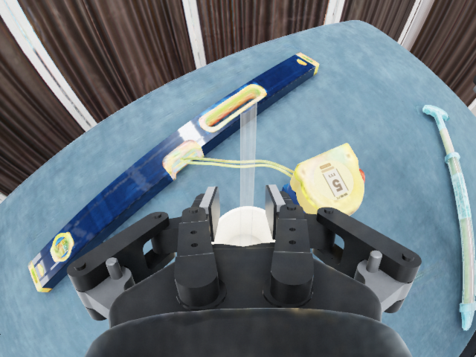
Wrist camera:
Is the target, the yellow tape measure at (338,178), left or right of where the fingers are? Looks like right.
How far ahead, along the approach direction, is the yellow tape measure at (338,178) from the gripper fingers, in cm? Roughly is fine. 5 cm ahead.
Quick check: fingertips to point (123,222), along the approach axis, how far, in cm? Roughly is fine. Roughly 10 cm ahead of the tips.
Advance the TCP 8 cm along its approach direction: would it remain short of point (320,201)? no
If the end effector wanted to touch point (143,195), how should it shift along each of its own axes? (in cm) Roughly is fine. Move the gripper 12 cm to the left, 4 cm down and 11 cm forward.
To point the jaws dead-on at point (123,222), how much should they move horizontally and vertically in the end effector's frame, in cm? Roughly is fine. The alignment correction needed for point (123,222) in the tool frame is 15 cm to the left and 7 cm down.
